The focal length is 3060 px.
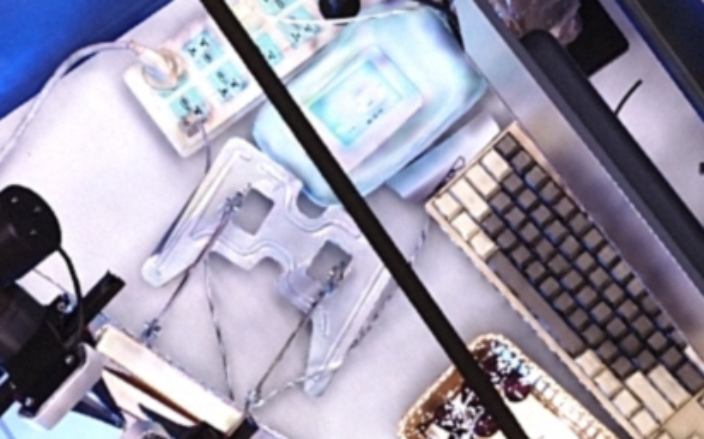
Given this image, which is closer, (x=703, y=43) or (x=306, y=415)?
(x=703, y=43)

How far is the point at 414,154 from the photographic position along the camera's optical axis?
2.748 meters

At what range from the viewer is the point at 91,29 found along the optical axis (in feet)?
8.997

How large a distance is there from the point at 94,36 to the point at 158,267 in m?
0.217

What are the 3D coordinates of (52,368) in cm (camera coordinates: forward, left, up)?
(236.0, 23.1, -11.4)

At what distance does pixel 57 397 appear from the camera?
2351mm

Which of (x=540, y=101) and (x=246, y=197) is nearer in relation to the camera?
(x=540, y=101)

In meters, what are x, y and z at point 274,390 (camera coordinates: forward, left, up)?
(2.769, 0.070, -0.154)

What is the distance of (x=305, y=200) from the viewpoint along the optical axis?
278.9 centimetres

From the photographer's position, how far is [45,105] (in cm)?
281.9

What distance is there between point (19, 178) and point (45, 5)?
270 mm

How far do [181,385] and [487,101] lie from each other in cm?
43.9

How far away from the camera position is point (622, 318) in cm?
271.9

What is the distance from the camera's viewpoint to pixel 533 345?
2.756 meters

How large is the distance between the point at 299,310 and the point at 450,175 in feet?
0.604

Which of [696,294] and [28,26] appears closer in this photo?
[696,294]

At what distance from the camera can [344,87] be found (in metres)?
2.746
